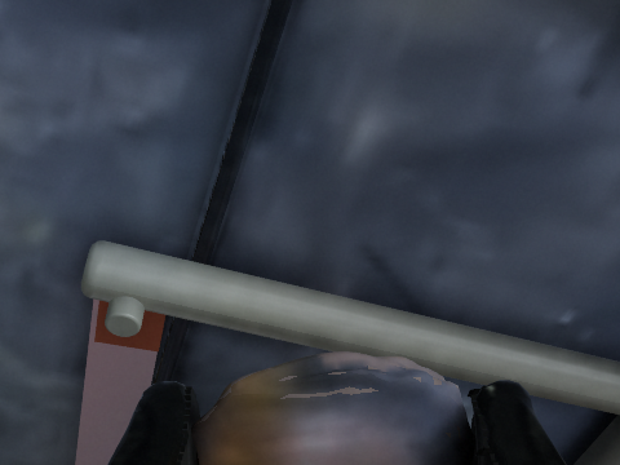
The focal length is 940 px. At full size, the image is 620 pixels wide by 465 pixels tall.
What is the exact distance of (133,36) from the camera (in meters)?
0.134

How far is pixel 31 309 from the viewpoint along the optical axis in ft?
0.580

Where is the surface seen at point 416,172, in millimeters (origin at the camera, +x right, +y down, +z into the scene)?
(17, -10, 151)

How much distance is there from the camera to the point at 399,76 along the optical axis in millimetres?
139

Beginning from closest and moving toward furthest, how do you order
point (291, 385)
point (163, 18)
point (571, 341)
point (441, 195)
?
point (291, 385)
point (163, 18)
point (441, 195)
point (571, 341)

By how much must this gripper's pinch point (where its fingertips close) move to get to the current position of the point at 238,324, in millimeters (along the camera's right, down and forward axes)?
(-15, -5, 52)

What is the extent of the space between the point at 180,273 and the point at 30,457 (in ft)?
0.267

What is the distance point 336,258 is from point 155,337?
1.42 inches

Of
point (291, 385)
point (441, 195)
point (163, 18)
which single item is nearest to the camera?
point (291, 385)

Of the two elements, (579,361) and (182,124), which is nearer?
(182,124)

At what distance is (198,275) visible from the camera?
0.522ft

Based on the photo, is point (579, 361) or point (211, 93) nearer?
point (211, 93)

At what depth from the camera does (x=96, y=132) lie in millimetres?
147

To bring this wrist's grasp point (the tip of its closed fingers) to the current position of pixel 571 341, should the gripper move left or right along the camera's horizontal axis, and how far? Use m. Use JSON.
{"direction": "right", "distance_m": 0.047}

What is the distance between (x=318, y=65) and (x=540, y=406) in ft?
0.316

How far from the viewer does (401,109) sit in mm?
143

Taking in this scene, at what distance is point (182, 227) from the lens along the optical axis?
0.161 meters

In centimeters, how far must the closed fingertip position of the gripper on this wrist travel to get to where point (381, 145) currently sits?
5.2

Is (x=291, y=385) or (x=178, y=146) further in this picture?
(x=178, y=146)

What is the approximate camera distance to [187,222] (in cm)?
16.0

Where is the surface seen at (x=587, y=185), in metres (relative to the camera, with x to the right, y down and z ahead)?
(0.045, -0.008, 0.152)

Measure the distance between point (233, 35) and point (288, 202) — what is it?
1.30 inches

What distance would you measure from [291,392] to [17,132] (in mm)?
74

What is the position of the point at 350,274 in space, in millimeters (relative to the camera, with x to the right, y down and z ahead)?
(7, 8, 168)

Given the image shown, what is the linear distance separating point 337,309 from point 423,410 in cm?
6.5

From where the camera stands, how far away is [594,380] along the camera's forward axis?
6.82 inches
